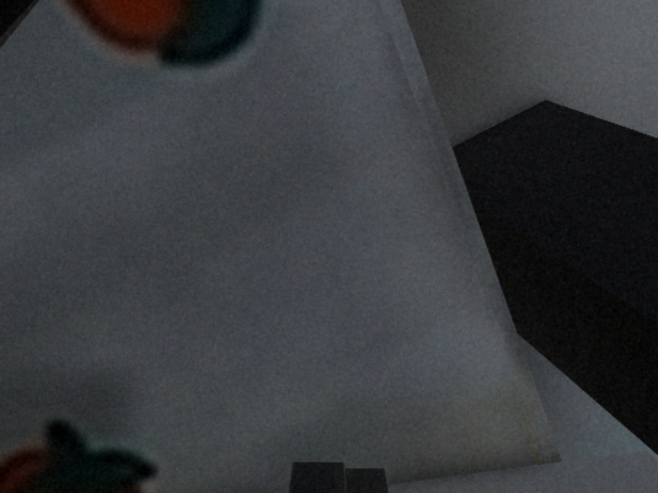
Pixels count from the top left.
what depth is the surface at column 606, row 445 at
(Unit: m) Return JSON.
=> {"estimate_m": 1.079}
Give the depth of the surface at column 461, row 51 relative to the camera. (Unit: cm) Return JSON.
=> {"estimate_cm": 93.1}
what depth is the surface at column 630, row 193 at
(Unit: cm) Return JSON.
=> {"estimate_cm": 71.7}
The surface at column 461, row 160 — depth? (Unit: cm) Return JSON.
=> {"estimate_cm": 90.7}
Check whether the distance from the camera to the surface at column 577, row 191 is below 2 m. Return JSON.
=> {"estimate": true}
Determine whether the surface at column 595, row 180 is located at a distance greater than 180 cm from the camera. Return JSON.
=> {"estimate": false}
